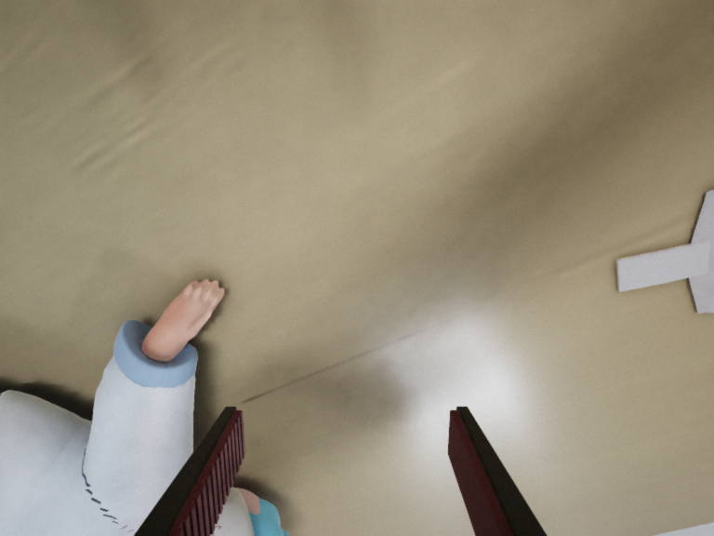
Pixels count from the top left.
Determine whether point x=186, y=445 or point x=0, y=94 is closer to the camera.
Answer: Point x=0, y=94
Compute the depth of point x=462, y=84 in camera coordinates. Give it in inches.
Answer: Around 7.8 inches
Can you measure point x=0, y=94 to point x=58, y=373 in inches?
Answer: Around 8.3 inches
Would you say point x=146, y=59 is behind point x=58, y=373, depth-wise, from the camera's view? (yes/no)
Answer: No
hey which is further back, point x=365, y=186 or point x=516, y=471
Answer: Point x=516, y=471
Determine the distance from point x=146, y=59 to point x=186, y=445. Give it in inches.
Answer: Around 9.5 inches
Estimate the distance that separates point x=516, y=471 and point x=462, y=84. Give it in inches.
Answer: Around 13.9 inches
